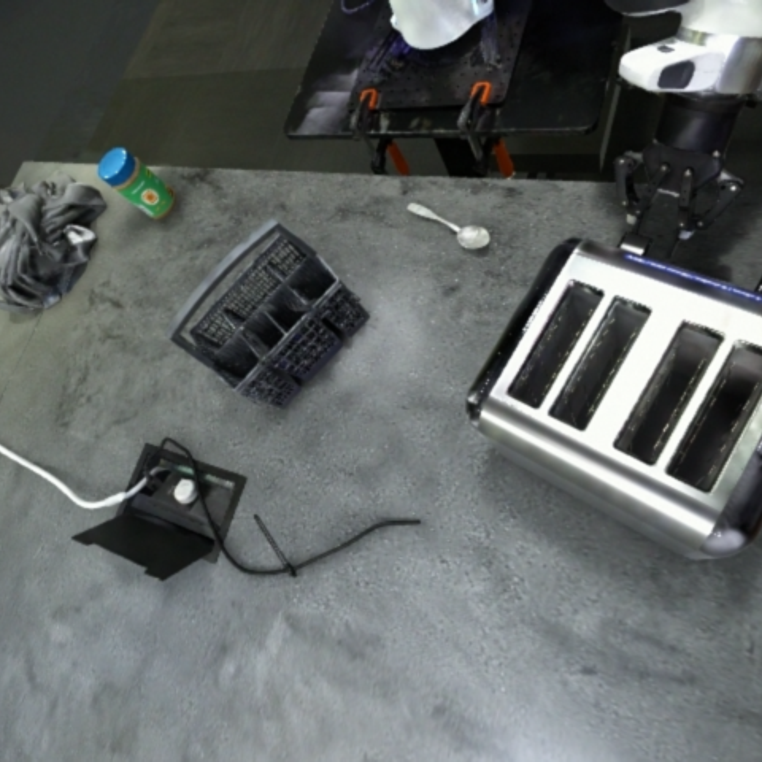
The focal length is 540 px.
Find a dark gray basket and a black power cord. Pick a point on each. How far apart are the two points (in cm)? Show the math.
Dark gray basket: pixel (273, 326), depth ≈ 82.2 cm
Black power cord: pixel (154, 480), depth ≈ 90.4 cm
Difference in the image plane ≈ 33.4 cm
Depth difference = 90.4 - 82.2 = 8.2 cm
Distance = √(difference in the image plane² + depth difference²) = √(33.4² + 8.2²) = 34.4 cm
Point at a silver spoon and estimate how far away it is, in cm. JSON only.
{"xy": [472, 237], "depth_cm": 82.8}
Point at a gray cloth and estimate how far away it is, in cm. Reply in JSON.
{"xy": [37, 254], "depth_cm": 113.2}
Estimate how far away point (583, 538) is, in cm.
64.3
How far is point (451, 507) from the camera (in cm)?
71.1
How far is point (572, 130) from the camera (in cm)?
82.9
